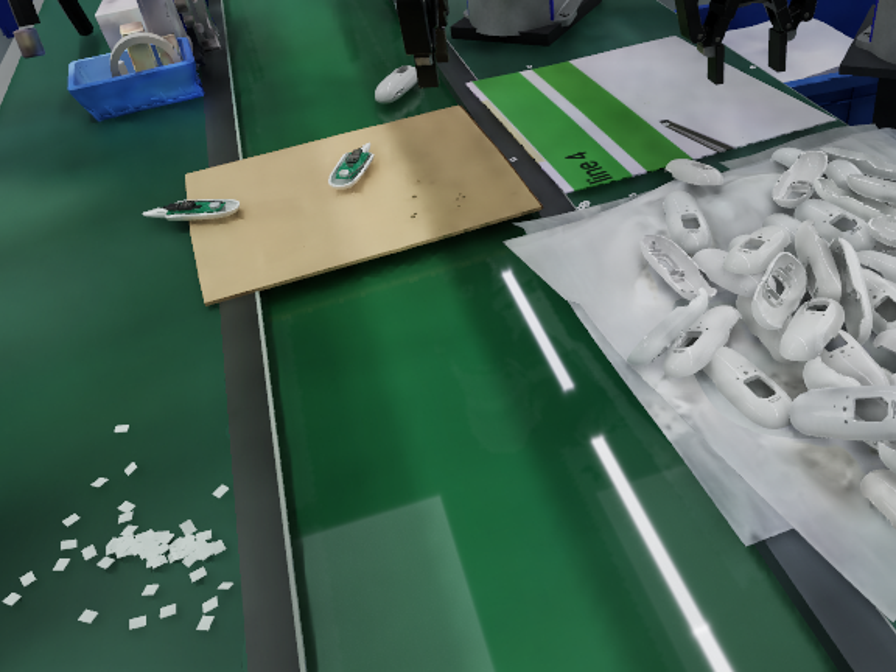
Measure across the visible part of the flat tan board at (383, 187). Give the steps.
True size ≈ 36.1 cm
Edges: (191, 241), (503, 154)
Size in the image = √((503 - 191)² + (241 - 154)²) = 324 px
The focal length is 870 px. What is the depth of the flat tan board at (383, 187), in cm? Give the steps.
Distance from the camera = focal length · true size / size in the image = 870 · 36.1 / 324 = 96.9 cm
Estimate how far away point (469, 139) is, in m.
1.065
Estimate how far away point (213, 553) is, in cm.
60.1
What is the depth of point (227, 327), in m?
0.809
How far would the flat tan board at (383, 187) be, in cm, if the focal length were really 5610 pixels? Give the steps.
Distance from the camera = focal length · true size / size in the image = 5610 · 36.1 / 324 = 625.1 cm
